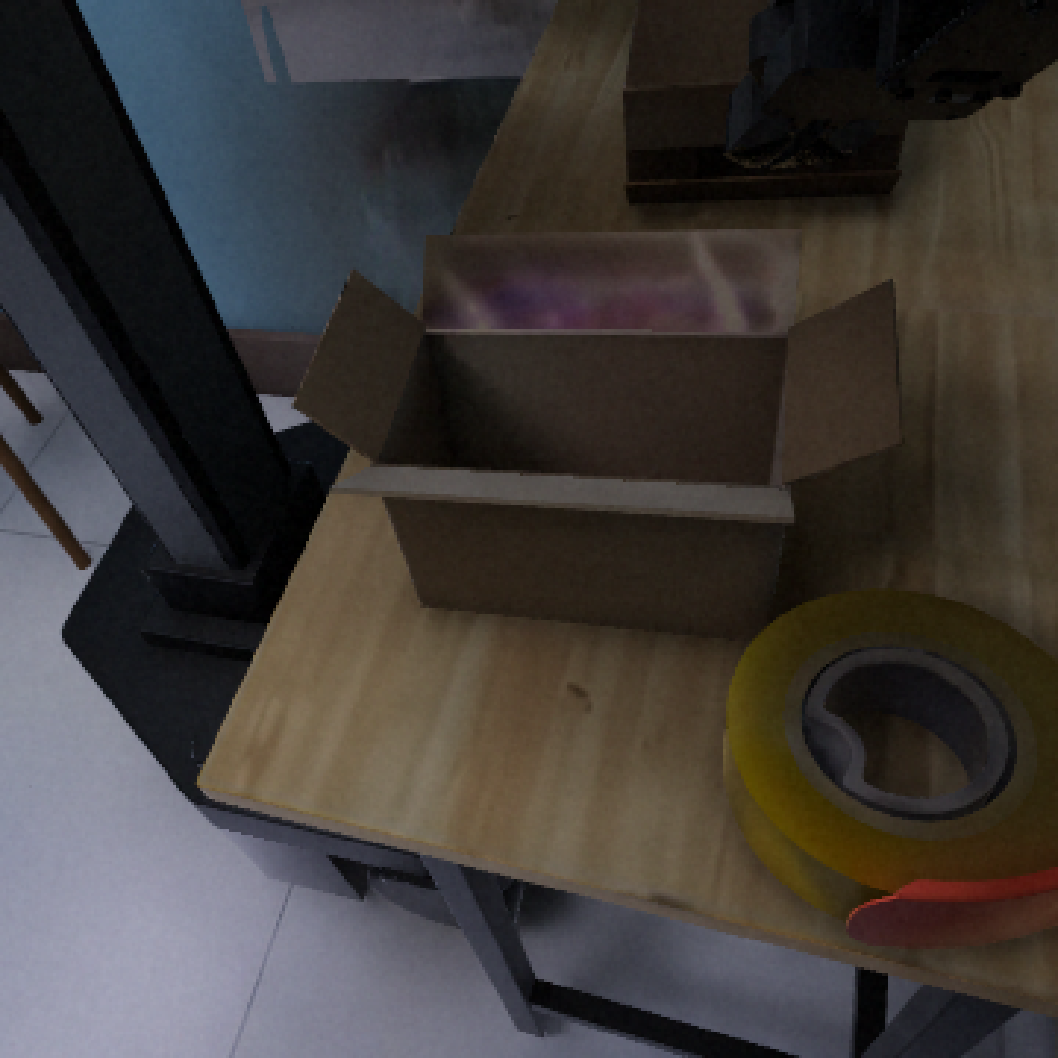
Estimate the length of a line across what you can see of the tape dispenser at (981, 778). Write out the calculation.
Real size ≈ 13.1 cm
Opposite edges: (890, 945), (1049, 654)
Size in the image = √((1049 − 890)² + (945 − 654)²) = 332 px
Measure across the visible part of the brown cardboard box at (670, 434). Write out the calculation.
Real size ≈ 22.5 cm
Opposite edges: (335, 434), (902, 434)
Size in the image = 902 − 335 = 567 px
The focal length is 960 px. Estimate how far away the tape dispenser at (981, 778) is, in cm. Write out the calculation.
Distance = focal length × real size ÷ size in the image = 960 × 13.1 ÷ 332 = 37.9 cm
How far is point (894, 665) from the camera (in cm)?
39.9
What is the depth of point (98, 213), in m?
0.74
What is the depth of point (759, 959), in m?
1.06
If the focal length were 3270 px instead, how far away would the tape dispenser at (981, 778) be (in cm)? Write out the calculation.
Distance = focal length × real size ÷ size in the image = 3270 × 13.1 ÷ 332 = 129.0 cm
